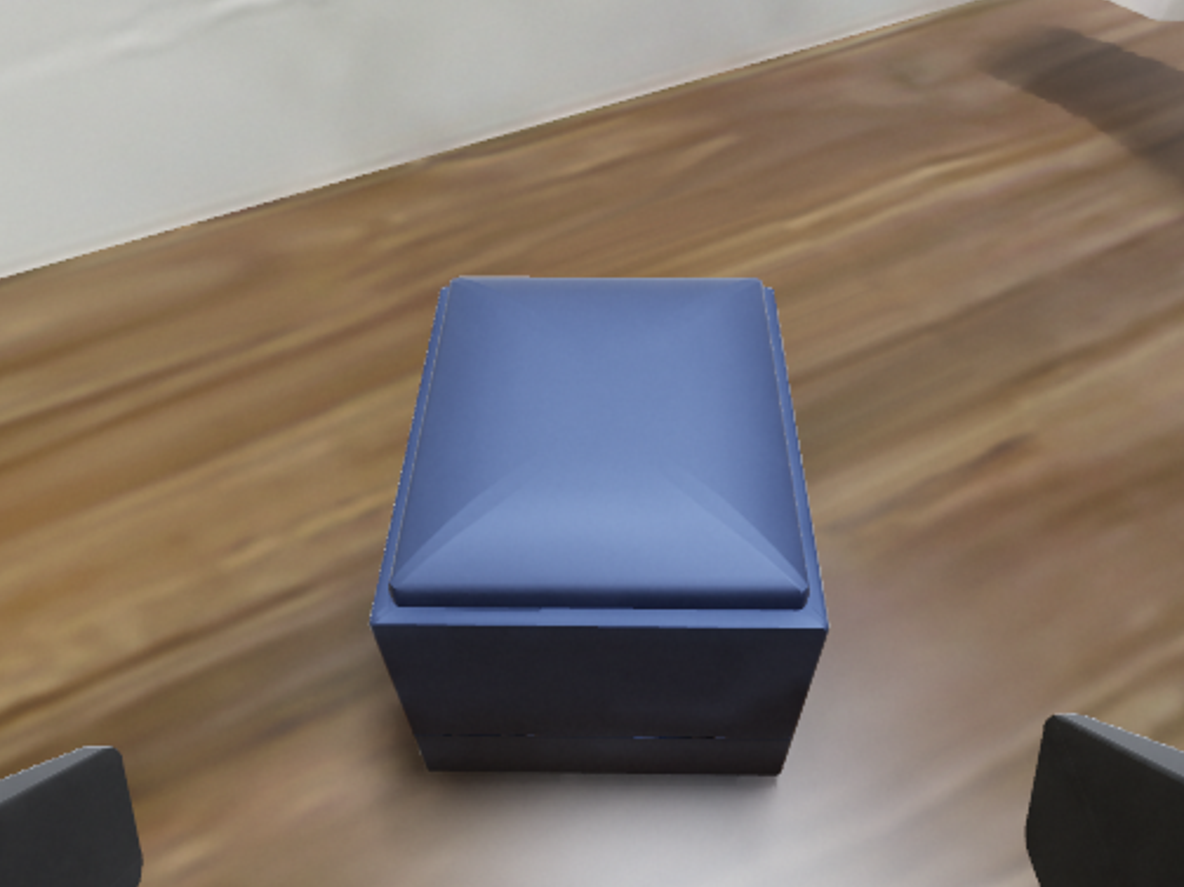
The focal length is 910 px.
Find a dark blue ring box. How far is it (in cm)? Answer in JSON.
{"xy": [523, 615], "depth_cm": 11.4}
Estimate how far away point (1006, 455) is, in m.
0.19
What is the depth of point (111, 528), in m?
0.18
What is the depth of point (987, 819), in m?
0.14
